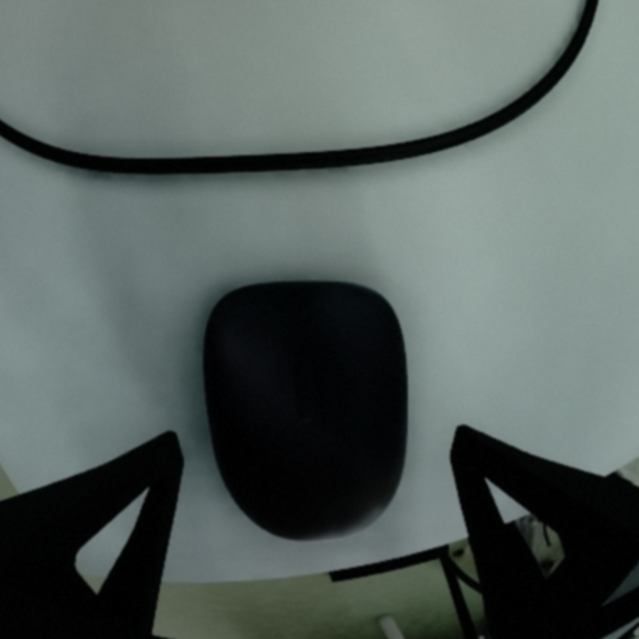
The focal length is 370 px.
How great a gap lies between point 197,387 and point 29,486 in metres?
0.138

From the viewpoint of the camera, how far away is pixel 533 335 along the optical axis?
0.423ft

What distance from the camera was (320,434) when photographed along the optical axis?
10.2 cm

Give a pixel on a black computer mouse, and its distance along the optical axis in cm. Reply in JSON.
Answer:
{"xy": [298, 376], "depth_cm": 9.5}

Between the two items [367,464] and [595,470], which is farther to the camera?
[595,470]

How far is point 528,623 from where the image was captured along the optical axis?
0.054 metres

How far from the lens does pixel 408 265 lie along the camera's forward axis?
119 millimetres

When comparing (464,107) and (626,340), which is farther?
(626,340)

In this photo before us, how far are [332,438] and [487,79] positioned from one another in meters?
0.132

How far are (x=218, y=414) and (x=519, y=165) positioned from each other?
0.134 meters

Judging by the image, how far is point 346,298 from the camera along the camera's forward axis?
102 mm

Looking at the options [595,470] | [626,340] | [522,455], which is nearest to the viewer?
[522,455]

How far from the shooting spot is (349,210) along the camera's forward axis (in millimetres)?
114

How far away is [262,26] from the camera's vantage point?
93 mm

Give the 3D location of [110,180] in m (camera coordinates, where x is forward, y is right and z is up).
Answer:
(0.106, -0.072, 0.048)

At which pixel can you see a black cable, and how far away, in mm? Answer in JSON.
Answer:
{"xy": [559, 66], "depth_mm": 93}

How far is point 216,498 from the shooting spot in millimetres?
146

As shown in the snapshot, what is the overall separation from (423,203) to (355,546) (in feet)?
0.524

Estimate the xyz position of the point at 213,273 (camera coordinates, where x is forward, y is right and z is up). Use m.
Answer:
(0.118, -0.035, 0.015)
